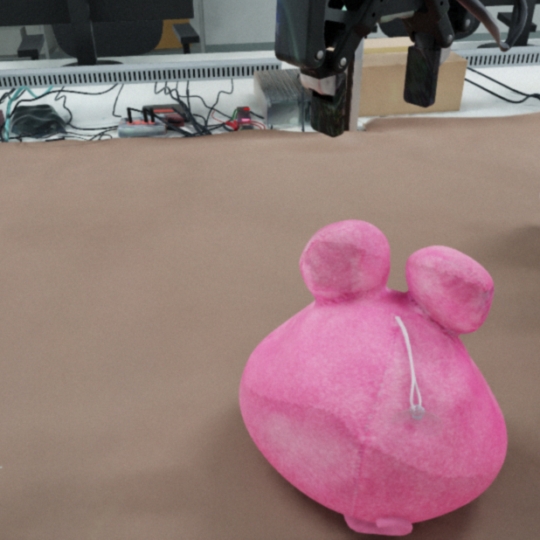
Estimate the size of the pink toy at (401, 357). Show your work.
Physical span ≈ 19.7 cm
Edges: (327, 507), (456, 250)
Apparent span = √((456 − 327)² + (507 − 250)²) = 288 px
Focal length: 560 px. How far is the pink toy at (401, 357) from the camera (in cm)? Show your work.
Distance = focal length × physical span ÷ apparent span = 560 × 19.7 ÷ 288 = 38.3 cm
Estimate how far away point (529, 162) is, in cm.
93.6
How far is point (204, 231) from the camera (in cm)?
77.5
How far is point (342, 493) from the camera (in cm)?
37.2
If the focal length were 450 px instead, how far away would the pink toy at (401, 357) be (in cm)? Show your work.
Distance = focal length × physical span ÷ apparent span = 450 × 19.7 ÷ 288 = 30.8 cm
